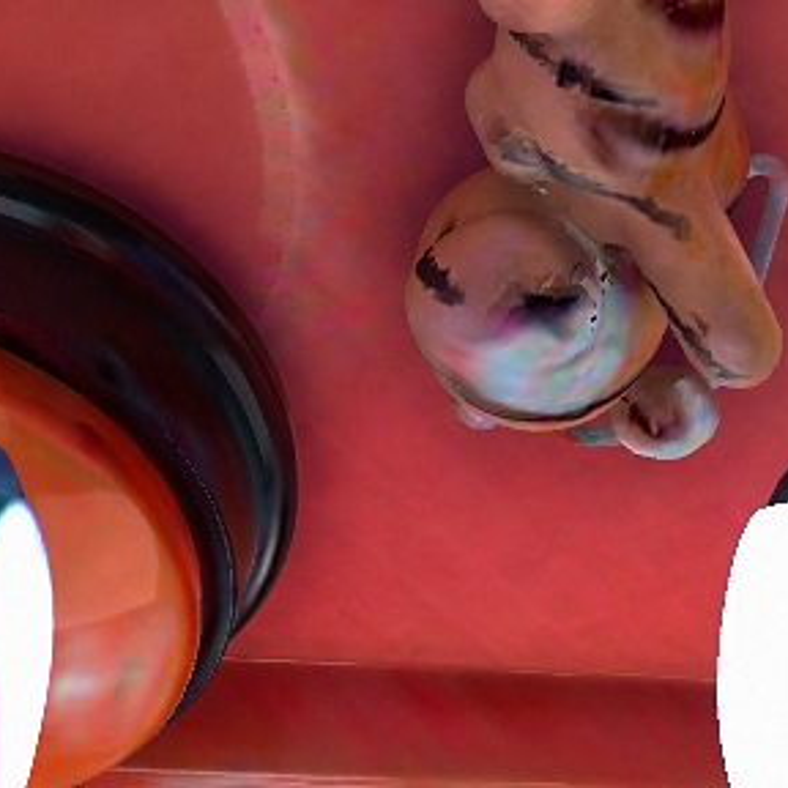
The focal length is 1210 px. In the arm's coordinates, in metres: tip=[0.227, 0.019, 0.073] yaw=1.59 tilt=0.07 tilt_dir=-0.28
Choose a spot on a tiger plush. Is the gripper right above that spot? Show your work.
Tiger plush: pixel (633, 157)
Where the gripper would land: (418, 156)
Gap right in the image: about 0.020 m
Gap up in the image: about 0.012 m
Image right, in the arm's axes = (cos(yaw), sin(yaw)) = (cos(1.59), sin(1.59)) = (-0.019, 1.000)
Image up, in the arm's axes = (-sin(yaw), cos(yaw)) = (-1.000, -0.019)
Move = gap right * image right + gap up * image up = 0.020 * (-0.019, 1.000) + 0.012 * (-1.000, -0.019) = (-0.012, 0.020) m
Goal = tip + move = (0.227, 0.019) + (-0.012, 0.020) = (0.215, 0.039) m
Distance to move = sqrt((-0.012)^2 + 0.020^2) = 0.023 m
Lined up (within 0.02 m)? 0.023 >= 0.02, so no
